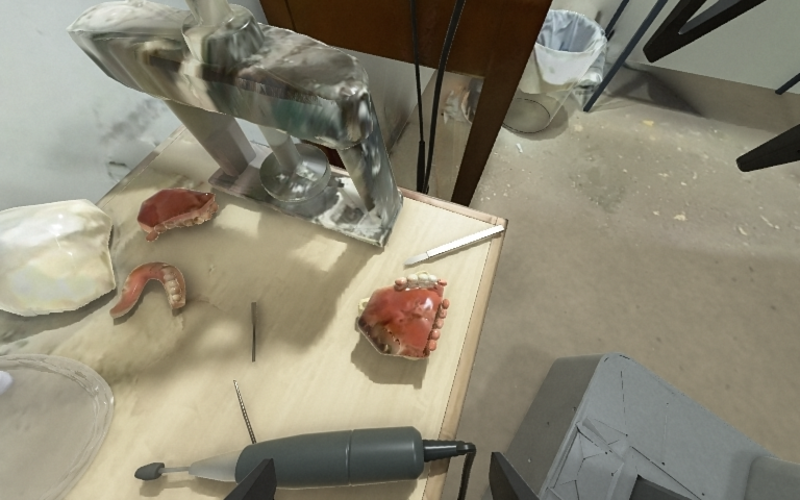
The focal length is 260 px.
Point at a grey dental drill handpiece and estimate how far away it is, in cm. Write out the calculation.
Pixel: (359, 446)
Edges: (134, 476), (456, 448)
Size in the image = sqrt((456 - 134)**2 + (476 - 448)**2) = 323 px
Physical size ~ 18.8 cm
Distance from the camera = focal length * physical size / size in the image = 260 * 18.8 / 323 = 15.1 cm
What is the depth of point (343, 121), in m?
0.12
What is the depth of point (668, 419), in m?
0.50
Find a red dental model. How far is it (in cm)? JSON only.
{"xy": [176, 205], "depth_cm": 22.0}
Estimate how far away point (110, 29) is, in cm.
14.1
